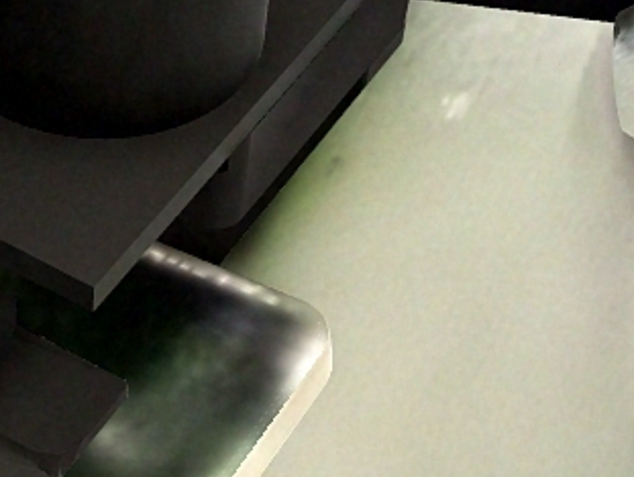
How far does the surface at (516, 200) lie from the point of view of this shot?
(1) 69 cm
(2) 34 cm
1
How far does the surface at (56, 437) lie from the point of view of this shot?
(1) 333 cm
(2) 37 cm
(3) 160 cm
(4) 77 cm
2
How far does the surface at (9, 141) lie from the point of view of this shot?
(1) 37 cm
(2) 21 cm
(3) 65 cm
(4) 12 cm
1
How far does the surface at (131, 25) lie from the point of view of this shot?
(1) 36 cm
(2) 114 cm
(3) 53 cm
(4) 77 cm
1
